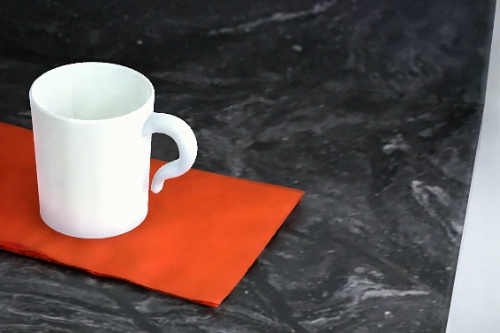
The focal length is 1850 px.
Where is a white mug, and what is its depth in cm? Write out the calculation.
Position in the image: (93, 113)
Edge pixels: (107, 63), (123, 233)
Size in pixels = √((123 − 107)² + (233 − 63)²) = 171 px
True size ≈ 10.2 cm
Distance = focal length × true size ÷ size in pixels = 1850 × 10.2 ÷ 171 = 110.4 cm
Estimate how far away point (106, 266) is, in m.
1.070
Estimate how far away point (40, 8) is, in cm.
127.8
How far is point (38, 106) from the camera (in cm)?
106.0
